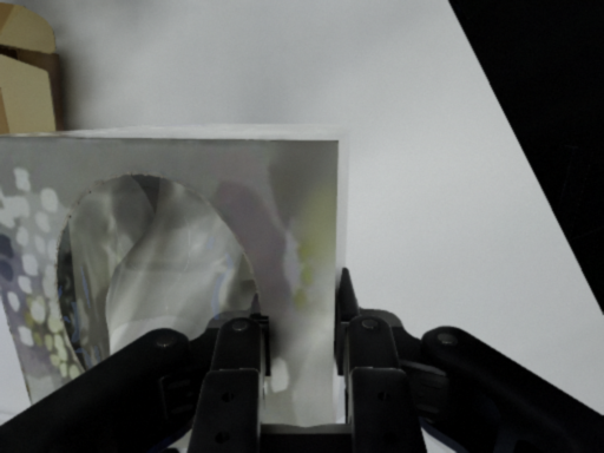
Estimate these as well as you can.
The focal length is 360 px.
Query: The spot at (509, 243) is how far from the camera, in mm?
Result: 347mm
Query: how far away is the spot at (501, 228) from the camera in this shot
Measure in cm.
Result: 34.3cm
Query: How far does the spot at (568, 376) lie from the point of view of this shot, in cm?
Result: 38.6cm
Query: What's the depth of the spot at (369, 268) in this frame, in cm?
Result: 37.1cm
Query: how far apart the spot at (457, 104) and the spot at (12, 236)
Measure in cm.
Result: 31.9cm
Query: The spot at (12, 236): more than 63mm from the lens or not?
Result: yes
